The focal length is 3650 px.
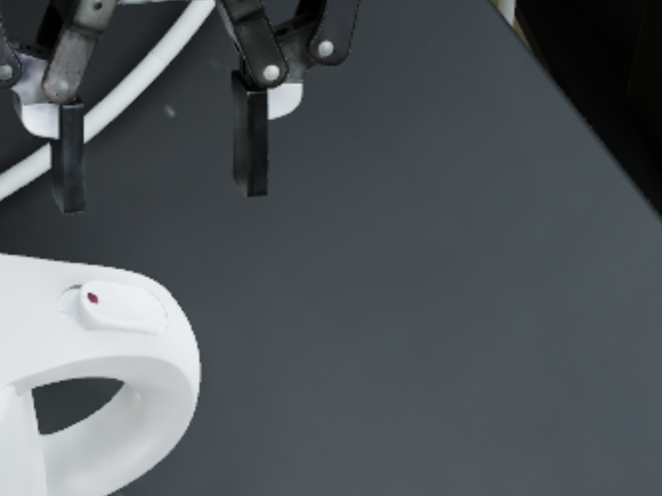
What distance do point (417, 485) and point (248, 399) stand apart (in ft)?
0.230

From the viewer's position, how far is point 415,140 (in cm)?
138.4

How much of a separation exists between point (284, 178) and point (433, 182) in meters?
0.056

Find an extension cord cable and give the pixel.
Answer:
[158,60]

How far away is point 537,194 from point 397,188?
5.3 cm

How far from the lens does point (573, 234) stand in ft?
4.486

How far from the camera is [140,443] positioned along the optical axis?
1.235 meters

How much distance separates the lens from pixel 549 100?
54.82 inches

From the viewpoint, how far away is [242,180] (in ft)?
3.910

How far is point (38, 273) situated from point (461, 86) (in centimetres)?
28.0

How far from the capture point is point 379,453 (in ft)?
4.350

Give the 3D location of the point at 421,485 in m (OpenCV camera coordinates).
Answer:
(0.033, 0.086, 1.321)

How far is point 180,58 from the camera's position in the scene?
139.8cm

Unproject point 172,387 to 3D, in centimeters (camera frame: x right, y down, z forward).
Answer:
(-5.2, 4.6, 119.4)

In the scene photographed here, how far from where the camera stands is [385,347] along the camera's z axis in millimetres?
1345
